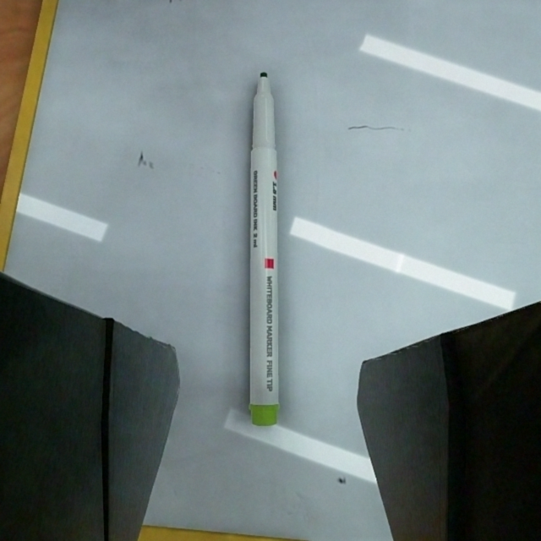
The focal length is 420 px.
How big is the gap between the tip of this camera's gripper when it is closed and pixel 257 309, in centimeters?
5.5

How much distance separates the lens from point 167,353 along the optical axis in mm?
86

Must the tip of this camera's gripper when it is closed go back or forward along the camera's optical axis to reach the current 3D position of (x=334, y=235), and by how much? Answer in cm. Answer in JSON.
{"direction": "forward", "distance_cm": 6.9}

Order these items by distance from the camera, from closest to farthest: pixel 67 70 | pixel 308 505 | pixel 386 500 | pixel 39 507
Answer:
pixel 39 507
pixel 386 500
pixel 308 505
pixel 67 70

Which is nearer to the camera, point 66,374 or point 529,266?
point 66,374

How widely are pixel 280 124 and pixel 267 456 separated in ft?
0.410

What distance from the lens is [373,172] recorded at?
0.166 meters

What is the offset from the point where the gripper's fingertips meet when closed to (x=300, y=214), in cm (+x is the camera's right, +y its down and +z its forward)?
(1.1, -3.9, 7.0)

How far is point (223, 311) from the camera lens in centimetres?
15.6

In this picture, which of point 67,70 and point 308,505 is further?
point 67,70

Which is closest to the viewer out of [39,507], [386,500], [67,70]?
[39,507]

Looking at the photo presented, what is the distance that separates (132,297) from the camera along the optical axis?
0.511ft

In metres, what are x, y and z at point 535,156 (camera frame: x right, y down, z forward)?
(0.106, -0.046, 0.169)

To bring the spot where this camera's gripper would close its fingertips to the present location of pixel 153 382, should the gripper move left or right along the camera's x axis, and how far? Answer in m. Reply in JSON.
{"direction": "left", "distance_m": 0.021}

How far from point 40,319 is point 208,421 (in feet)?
0.399

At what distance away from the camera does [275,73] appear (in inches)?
6.77

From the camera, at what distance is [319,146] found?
6.59 inches

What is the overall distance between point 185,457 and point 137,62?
15.3cm

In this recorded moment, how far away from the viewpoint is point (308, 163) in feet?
0.545

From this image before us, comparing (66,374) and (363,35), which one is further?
(363,35)

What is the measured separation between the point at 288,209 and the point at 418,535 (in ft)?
0.398

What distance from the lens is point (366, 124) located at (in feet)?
0.556

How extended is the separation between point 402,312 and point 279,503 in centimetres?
8.1

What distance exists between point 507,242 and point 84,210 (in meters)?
0.163

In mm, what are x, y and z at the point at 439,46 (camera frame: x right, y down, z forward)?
(71, -93, 176)

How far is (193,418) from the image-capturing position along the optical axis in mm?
150

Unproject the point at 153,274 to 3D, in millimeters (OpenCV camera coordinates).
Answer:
(-44, 1, 157)
